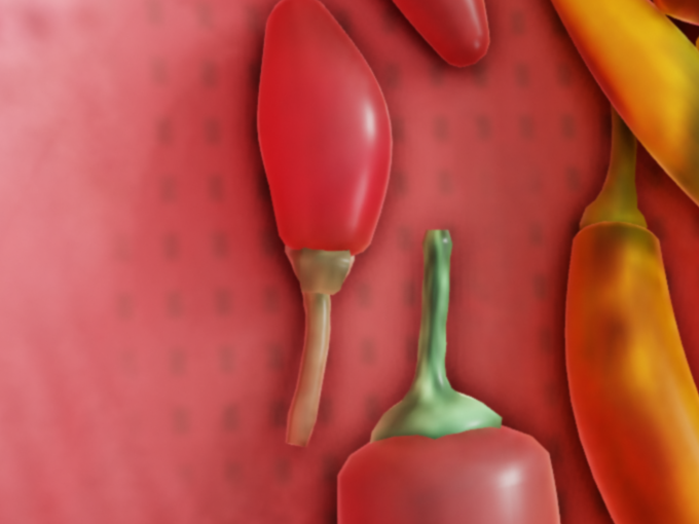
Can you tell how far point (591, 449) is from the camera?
13.0 centimetres

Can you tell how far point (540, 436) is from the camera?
13.9 centimetres

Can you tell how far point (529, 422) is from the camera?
13.9 centimetres

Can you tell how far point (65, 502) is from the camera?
12.9 centimetres

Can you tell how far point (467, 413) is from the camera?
12.1 centimetres

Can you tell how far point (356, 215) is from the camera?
12.8 centimetres

